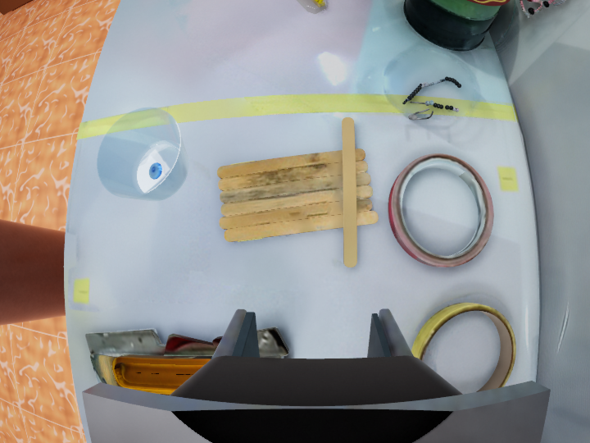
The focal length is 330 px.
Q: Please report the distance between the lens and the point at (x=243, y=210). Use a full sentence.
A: Measured from the camera, the point at (x=243, y=210) is 0.236 meters away.
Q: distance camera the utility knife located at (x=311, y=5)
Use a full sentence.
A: From the lens, the utility knife located at (x=311, y=5) is about 0.255 meters away.
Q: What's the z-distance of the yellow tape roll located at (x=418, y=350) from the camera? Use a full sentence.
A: Judging by eye, the yellow tape roll located at (x=418, y=350) is 0.203 meters from the camera.
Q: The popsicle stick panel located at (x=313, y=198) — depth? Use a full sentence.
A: The range from the camera to the popsicle stick panel located at (x=313, y=198) is 0.235 meters.
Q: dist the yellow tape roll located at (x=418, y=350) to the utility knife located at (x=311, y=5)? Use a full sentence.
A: The Euclidean distance from the yellow tape roll located at (x=418, y=350) to the utility knife located at (x=311, y=5) measures 0.303 meters.
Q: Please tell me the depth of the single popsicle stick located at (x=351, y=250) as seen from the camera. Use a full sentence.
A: From where the picture was taken, the single popsicle stick located at (x=351, y=250) is about 0.226 meters away.
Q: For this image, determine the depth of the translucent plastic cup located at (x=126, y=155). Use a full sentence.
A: The distance between the lens and the translucent plastic cup located at (x=126, y=155) is 0.233 meters.
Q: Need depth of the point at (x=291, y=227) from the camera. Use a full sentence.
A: The point at (x=291, y=227) lies at roughly 0.232 meters from the camera.
